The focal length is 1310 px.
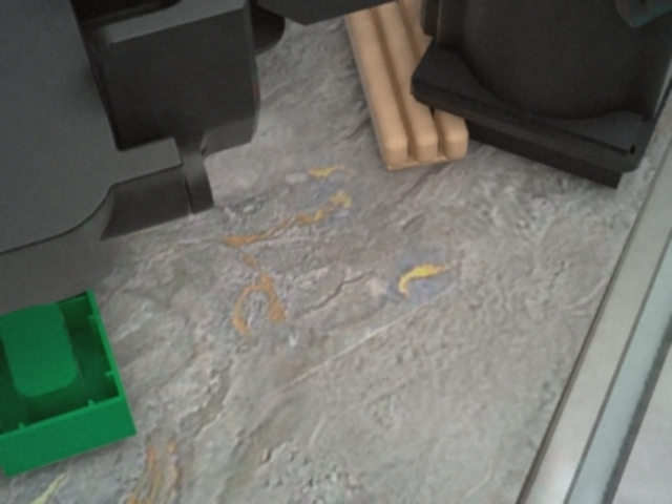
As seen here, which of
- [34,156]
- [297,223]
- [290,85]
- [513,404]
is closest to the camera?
[34,156]

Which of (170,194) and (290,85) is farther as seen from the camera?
(290,85)

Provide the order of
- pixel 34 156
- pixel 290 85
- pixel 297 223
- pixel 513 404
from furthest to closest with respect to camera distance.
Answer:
pixel 290 85 > pixel 297 223 > pixel 513 404 > pixel 34 156

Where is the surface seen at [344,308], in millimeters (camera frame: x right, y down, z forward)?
(2, 14, 337)

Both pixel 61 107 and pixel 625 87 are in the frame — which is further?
pixel 625 87

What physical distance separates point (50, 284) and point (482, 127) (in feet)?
0.685

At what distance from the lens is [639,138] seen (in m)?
0.345

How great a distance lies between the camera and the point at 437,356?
12.97 inches

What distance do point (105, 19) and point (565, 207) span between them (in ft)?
0.660

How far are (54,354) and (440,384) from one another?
0.308 ft

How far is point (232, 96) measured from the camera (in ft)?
0.517

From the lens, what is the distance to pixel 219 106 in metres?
0.158

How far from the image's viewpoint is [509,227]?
351 mm

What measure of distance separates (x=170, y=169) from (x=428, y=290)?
0.634ft

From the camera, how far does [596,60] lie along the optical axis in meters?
0.327

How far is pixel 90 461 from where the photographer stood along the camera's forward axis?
31.5 cm

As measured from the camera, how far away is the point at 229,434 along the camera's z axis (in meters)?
0.318

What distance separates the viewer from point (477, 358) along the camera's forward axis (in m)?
0.329

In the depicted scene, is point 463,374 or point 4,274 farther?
point 463,374

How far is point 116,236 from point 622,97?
21.1cm

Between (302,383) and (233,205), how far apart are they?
5.8 centimetres

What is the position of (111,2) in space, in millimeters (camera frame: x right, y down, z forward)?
(-30, -33, 176)

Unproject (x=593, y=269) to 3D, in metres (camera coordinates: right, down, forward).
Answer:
(0.067, 0.005, 0.343)
